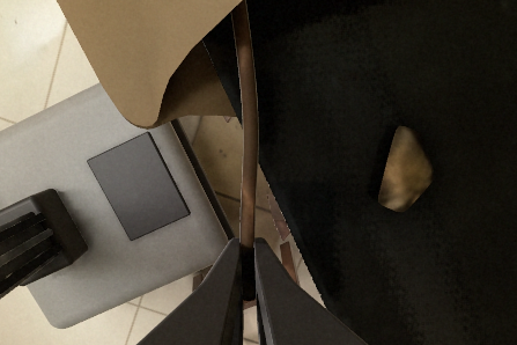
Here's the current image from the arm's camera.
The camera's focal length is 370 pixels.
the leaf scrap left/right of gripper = right
